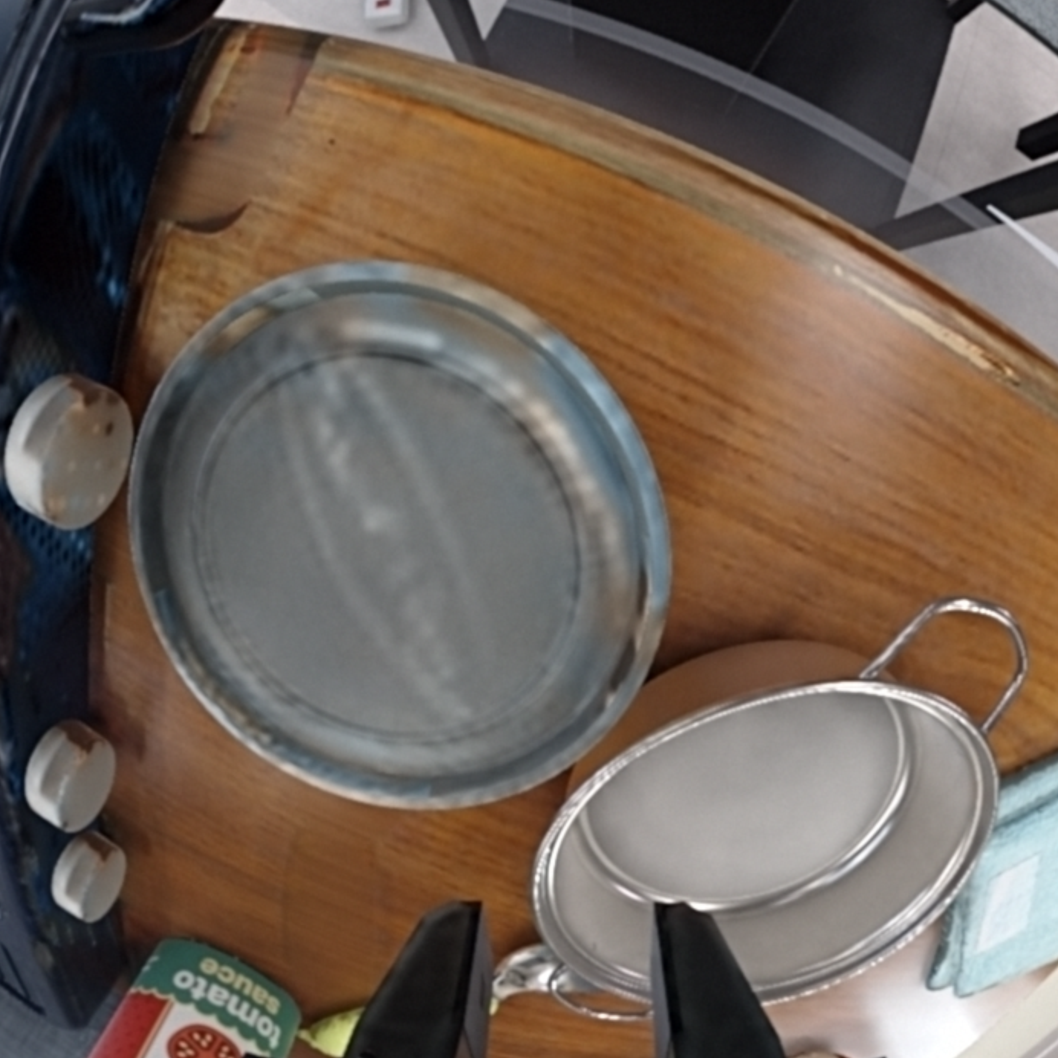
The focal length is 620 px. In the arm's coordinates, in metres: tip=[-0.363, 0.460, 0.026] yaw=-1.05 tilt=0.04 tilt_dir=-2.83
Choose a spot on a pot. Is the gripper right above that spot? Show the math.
Pot: pixel (818, 873)
Going straight down, the gripper lands at: (573, 814)
Error right in the image: about 0.067 m
Error up in the image: about -0.030 m
Image right, in the arm's axes = (cos(yaw), sin(yaw)) = (cos(-1.05), sin(-1.05)) = (0.498, -0.867)
Image up, in the arm's axes = (-sin(yaw), cos(yaw)) = (0.867, 0.498)
Move = error right * image right + error up * image up = 0.067 * (0.498, -0.867) + (-0.030) * (0.867, 0.498) = (0.007, -0.073) m
New position = tip + move = (-0.363, 0.460) + (0.007, -0.073) = (-0.356, 0.387) m
Length of the move = sqrt(0.007^2 + (-0.073)^2) = 0.073 m
Lined up (within 0.02 m)? 0.073 >= 0.02, so no
